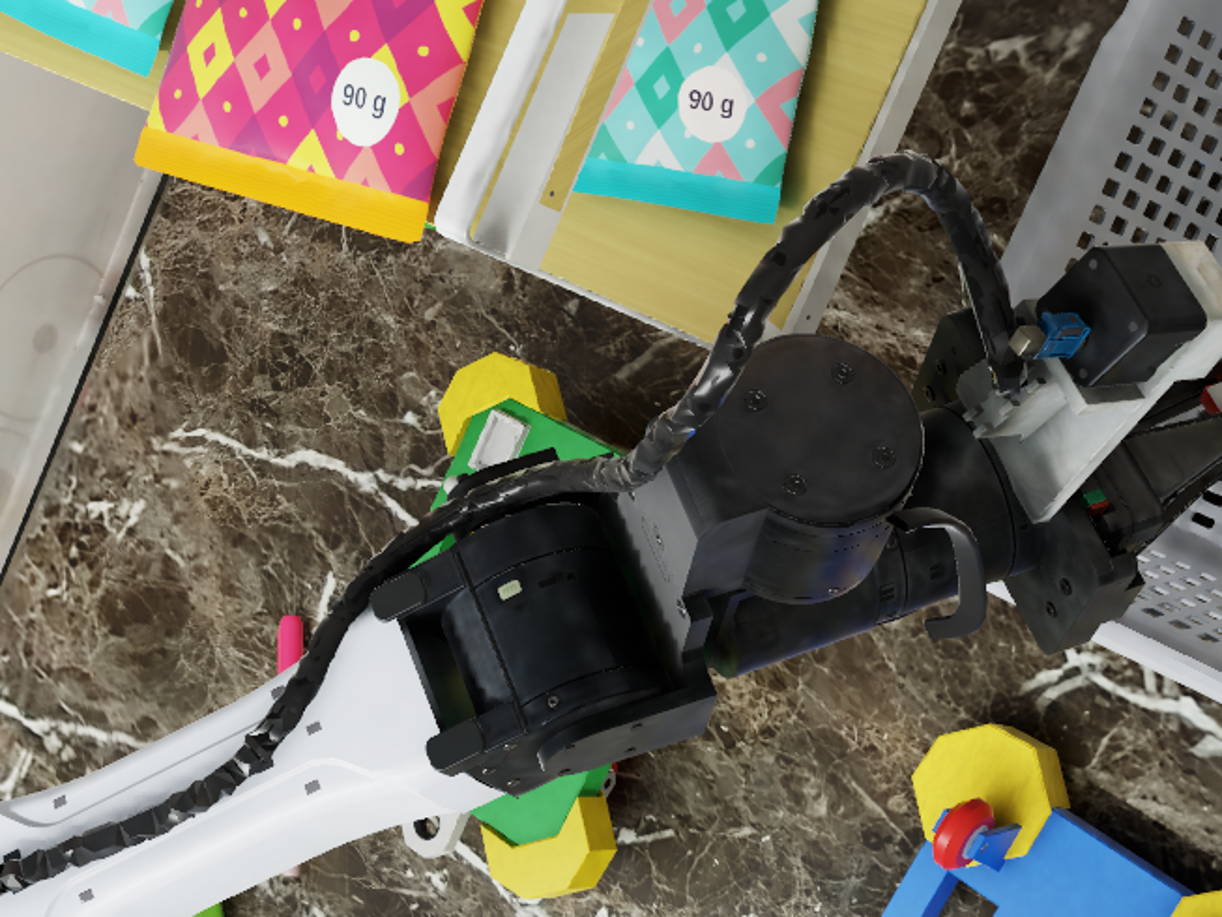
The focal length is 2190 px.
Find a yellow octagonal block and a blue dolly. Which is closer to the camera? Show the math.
Yellow octagonal block: pixel (519, 869), depth ≈ 94.3 cm
Blue dolly: pixel (972, 811), depth ≈ 82.3 cm
Depths: 82.3 < 94.3
Closer to the camera: blue dolly
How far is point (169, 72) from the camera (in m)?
0.731
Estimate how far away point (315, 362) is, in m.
1.141
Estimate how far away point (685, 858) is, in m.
0.961
